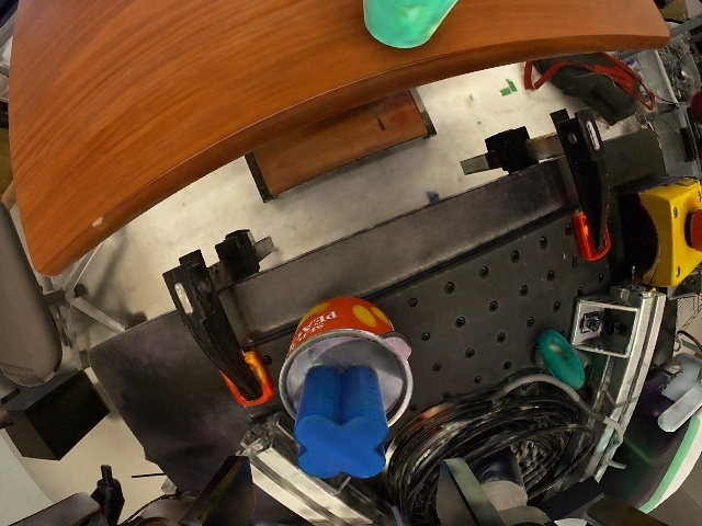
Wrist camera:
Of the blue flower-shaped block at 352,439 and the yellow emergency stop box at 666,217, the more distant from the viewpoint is the yellow emergency stop box.
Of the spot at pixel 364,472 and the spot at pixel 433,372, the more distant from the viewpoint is the spot at pixel 433,372.
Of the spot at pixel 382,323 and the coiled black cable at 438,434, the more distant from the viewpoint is the coiled black cable at 438,434.
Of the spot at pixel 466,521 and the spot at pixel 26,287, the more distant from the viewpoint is the spot at pixel 26,287.
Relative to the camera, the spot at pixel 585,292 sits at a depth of 0.191 m.
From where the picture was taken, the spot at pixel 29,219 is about 0.142 m away.
